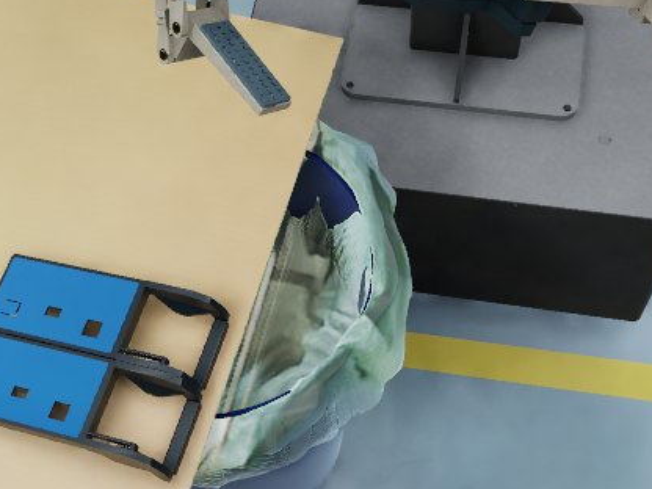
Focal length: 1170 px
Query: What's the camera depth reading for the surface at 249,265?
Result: approximately 102.0 cm
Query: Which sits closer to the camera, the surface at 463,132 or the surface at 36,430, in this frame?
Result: the surface at 36,430
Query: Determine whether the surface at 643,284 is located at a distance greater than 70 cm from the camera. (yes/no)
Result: yes
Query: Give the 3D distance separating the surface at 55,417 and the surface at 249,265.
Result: approximately 21.1 cm
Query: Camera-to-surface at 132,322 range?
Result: approximately 96.3 cm
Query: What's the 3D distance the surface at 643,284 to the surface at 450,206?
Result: approximately 25.2 cm
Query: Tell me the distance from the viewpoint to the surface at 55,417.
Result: approximately 95.8 cm
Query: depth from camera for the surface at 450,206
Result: approximately 125.8 cm
